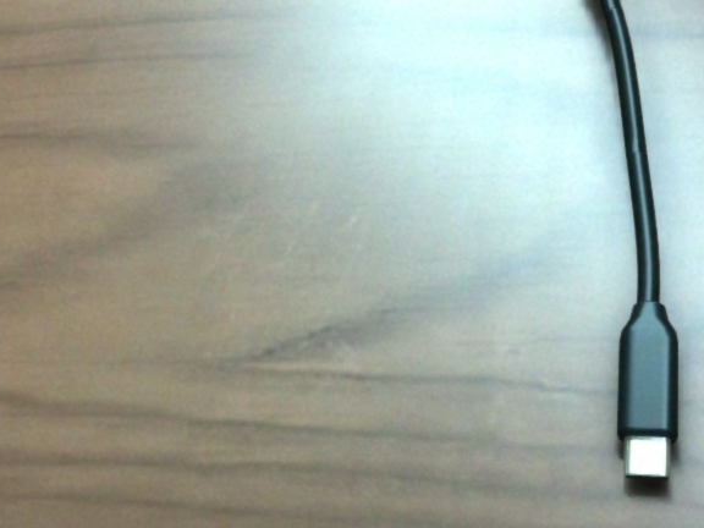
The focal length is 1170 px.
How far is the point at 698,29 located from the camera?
0.26 metres

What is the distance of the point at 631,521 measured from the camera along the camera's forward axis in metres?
0.21

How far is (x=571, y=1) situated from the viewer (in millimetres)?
268

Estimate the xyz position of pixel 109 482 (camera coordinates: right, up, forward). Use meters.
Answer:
(-0.049, -0.044, 0.239)

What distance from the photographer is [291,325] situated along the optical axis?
246 mm

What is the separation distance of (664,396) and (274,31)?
0.428 ft

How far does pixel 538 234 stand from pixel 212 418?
77 millimetres

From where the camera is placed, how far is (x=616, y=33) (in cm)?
25.1

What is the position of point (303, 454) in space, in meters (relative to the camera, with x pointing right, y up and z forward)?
(-0.010, -0.038, 0.232)

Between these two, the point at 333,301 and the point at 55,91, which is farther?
the point at 55,91

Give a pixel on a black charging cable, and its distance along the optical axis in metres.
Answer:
(639, 190), 0.237 metres

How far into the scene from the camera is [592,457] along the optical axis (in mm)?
219

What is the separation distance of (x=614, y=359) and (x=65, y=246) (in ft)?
0.41

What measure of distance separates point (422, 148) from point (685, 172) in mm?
56

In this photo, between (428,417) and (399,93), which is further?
(399,93)

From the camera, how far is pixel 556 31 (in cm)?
26.5

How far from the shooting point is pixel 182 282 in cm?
25.7
